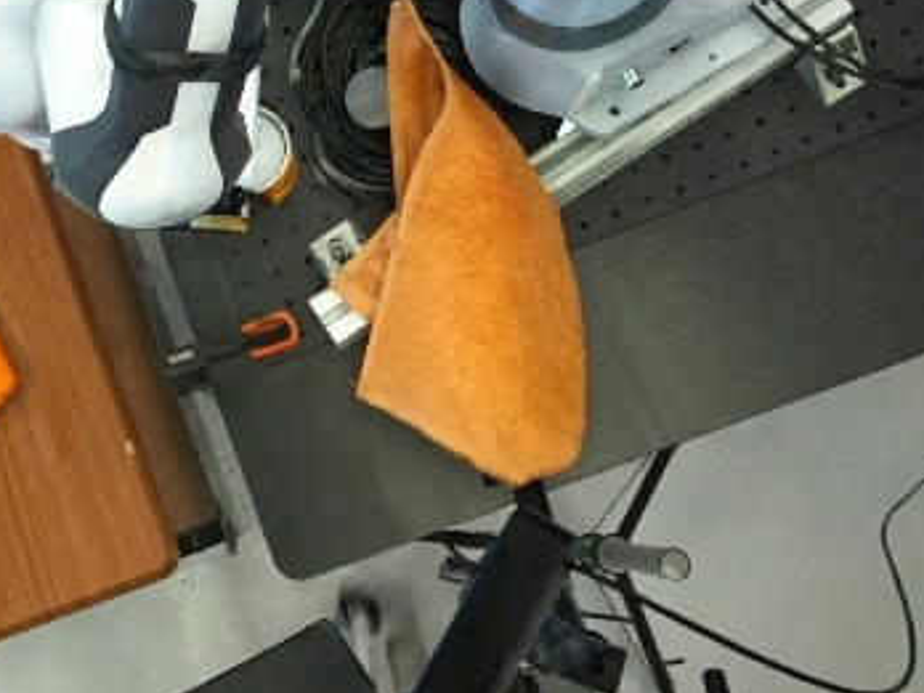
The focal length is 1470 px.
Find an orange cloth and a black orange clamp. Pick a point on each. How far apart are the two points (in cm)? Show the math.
Orange cloth: pixel (455, 341), depth ≈ 101.8 cm
Black orange clamp: pixel (195, 359), depth ≈ 107.9 cm
Gap in the image plane ≈ 18.4 cm
Depth gap = 107.9 − 101.8 = 6.1 cm
Total distance = √(gap in the image plane² + depth gap²) = √(18.4² + 6.1²) = 19.4 cm
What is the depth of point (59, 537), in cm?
110.8
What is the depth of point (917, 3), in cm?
110.7
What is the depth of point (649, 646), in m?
1.561
